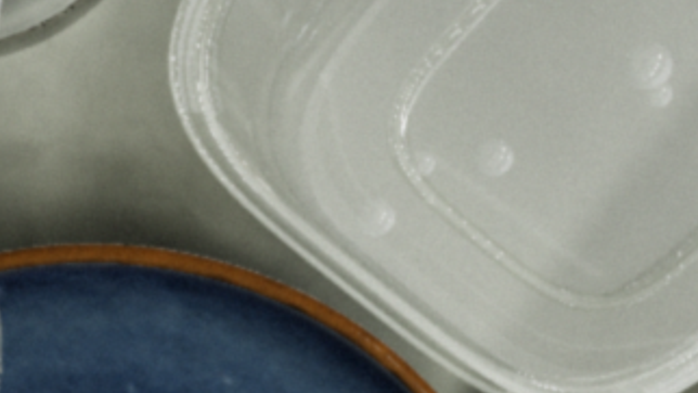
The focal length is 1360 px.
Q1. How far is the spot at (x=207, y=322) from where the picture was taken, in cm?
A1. I'd say 35.3 cm.

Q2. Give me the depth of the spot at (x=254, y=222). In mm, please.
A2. The depth is 357 mm.

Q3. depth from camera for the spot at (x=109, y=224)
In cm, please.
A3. I'd estimate 35.8 cm.

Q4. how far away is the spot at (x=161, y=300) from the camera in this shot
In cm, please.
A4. That's 35.0 cm.

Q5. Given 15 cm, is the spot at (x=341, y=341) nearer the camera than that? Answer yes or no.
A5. No

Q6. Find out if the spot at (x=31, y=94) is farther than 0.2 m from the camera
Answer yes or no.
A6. Yes

